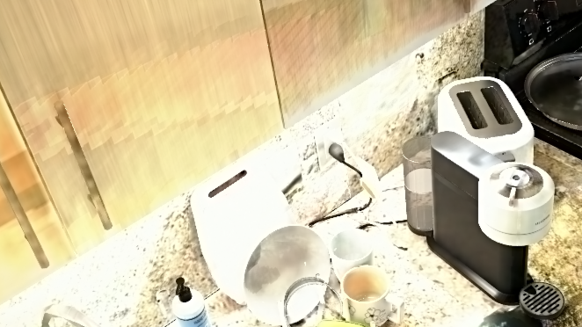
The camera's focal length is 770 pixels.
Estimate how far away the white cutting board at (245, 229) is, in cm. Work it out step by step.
Real size: about 22.4 cm
Opposite edges: (204, 257), (288, 202)
Apparent size = sqrt((288 - 204)^2 + (257 - 202)^2) = 100 px
Depth = focal length * real size / apparent size = 770 * 22.4 / 100 = 172.5 cm
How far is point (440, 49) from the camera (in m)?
1.88
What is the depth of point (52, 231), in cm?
101.2
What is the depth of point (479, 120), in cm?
180.7
